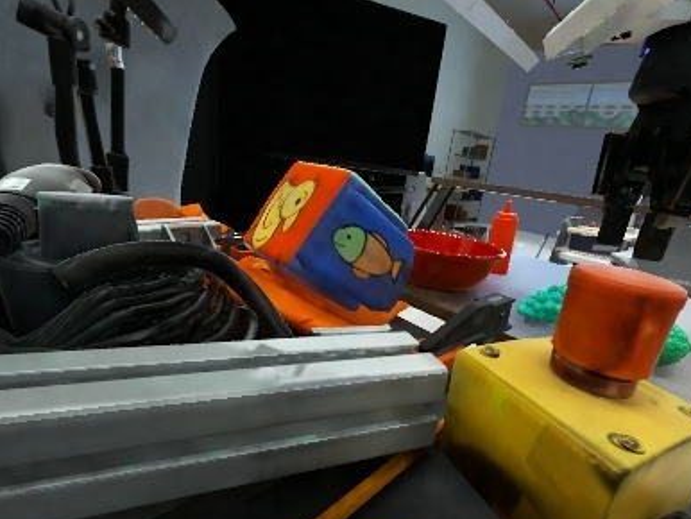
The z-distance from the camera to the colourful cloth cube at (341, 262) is 0.242 metres.
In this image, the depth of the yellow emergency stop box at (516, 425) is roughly 0.126 metres.
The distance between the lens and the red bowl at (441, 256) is 0.398 metres.
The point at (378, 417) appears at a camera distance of 0.153 metres.
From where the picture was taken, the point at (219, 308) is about 0.218 metres away.
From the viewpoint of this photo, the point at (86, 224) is 0.191 metres away.
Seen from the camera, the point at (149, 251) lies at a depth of 0.193 metres.
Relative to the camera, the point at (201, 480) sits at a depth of 0.122 metres.
